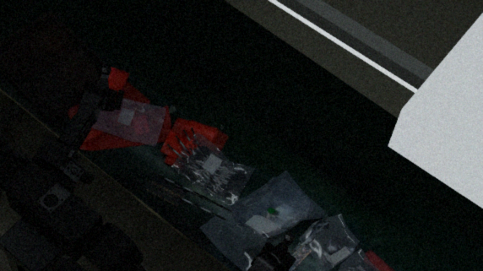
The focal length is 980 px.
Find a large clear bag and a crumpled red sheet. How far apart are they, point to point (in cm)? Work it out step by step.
Large clear bag: at (254, 216), depth ≈ 316.6 cm
Crumpled red sheet: at (208, 132), depth ≈ 333.9 cm
Offset in the image plane ≈ 30.9 cm
Depth offset = 333.9 - 316.6 = 17.3 cm
Total distance = √(offset in the image plane² + depth offset²) = √(30.9² + 17.3²) = 35.4 cm
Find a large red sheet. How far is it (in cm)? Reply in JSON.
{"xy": [96, 142], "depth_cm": 334.0}
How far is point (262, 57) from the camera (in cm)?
355.3
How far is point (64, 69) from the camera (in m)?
3.472
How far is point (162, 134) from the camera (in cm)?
336.8
